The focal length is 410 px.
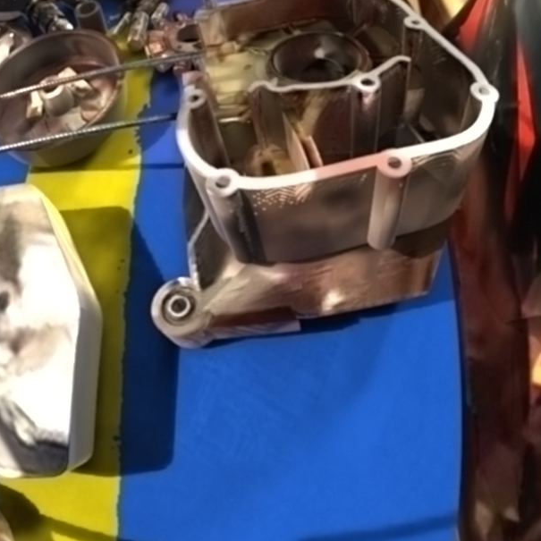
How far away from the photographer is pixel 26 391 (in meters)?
0.209

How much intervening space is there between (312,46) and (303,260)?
14.9cm

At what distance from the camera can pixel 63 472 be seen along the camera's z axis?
0.659 feet

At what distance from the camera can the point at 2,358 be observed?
0.212 m

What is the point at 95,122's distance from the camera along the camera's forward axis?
0.275 metres

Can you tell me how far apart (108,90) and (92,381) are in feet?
0.814

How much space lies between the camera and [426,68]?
216 millimetres

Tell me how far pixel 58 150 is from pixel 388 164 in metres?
0.247

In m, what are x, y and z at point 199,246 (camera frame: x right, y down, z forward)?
(-0.045, -0.015, 0.260)

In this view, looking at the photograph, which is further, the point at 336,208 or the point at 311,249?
the point at 311,249

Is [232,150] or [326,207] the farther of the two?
[232,150]

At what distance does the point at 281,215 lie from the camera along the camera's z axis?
177 millimetres

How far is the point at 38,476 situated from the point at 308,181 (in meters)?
0.224

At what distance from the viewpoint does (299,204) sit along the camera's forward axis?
0.561 feet

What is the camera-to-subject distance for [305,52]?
0.828 ft

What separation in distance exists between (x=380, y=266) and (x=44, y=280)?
20.6cm

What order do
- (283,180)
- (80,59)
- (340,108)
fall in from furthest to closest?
(80,59) > (340,108) > (283,180)

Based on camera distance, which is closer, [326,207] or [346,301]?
[326,207]

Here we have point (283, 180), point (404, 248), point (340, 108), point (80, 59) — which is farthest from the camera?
point (80, 59)

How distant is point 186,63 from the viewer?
1.062 feet

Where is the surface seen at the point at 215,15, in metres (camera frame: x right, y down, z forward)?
(-0.033, -0.169, 0.233)

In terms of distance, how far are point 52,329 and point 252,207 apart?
0.148 m

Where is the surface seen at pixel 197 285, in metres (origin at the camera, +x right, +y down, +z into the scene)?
(-0.046, 0.010, 0.257)
